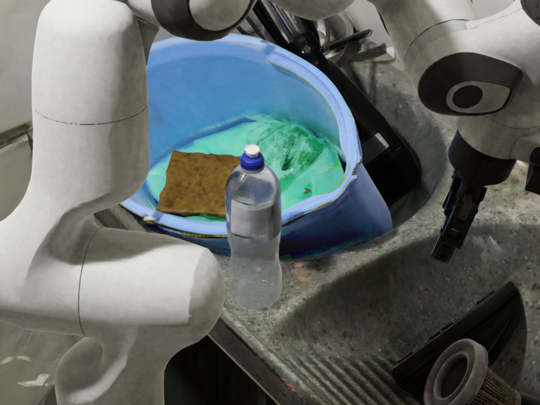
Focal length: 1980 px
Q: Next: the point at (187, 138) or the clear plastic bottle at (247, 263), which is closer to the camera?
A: In the depth comparison of the point at (187, 138) and the clear plastic bottle at (247, 263), the closer one is the clear plastic bottle at (247, 263).
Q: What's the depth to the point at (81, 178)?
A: The range from the camera to the point at (81, 178) is 1.85 m.
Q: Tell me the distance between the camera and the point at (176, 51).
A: From the lens, the point at (176, 51) is about 2.71 m away.
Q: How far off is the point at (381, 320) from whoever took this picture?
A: From the viewpoint of this photo, the point at (381, 320) is 2.54 m away.
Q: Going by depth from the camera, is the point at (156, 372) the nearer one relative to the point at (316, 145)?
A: Yep.
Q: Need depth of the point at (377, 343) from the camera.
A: Looking through the camera, the point at (377, 343) is about 2.53 m away.
